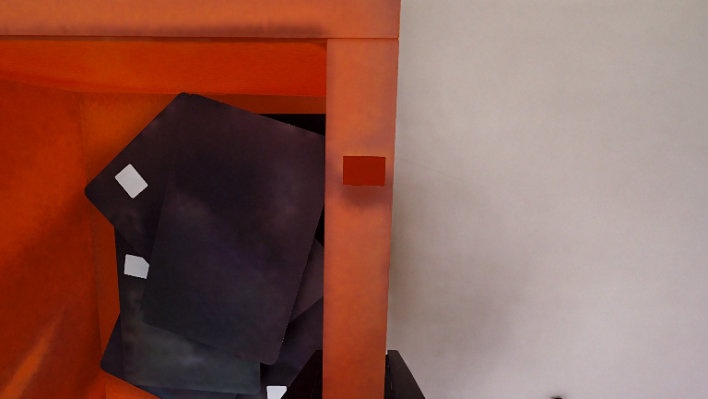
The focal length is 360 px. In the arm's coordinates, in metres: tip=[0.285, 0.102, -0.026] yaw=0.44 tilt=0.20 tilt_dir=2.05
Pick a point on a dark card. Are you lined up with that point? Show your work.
Dark card: at (112, 358)
Where the gripper would land: (363, 267)
Offset right in the image ≈ -0.097 m
Offset up in the image ≈ -0.032 m
Image right, in the arm's axes = (cos(yaw), sin(yaw)) = (cos(0.44), sin(0.44)) = (0.905, 0.426)
Image up, in the arm's axes = (-sin(yaw), cos(yaw)) = (-0.426, 0.905)
Move = offset right * image right + offset up * image up = -0.097 * (0.905, 0.426) + (-0.032) * (-0.426, 0.905) = (-0.074, -0.070) m
Goal = tip + move = (0.285, 0.102) + (-0.074, -0.070) = (0.211, 0.032) m
Length of the move = sqrt((-0.074)^2 + (-0.070)^2) = 0.102 m
Lined up (within 0.02 m)? 0.102 >= 0.02, so no
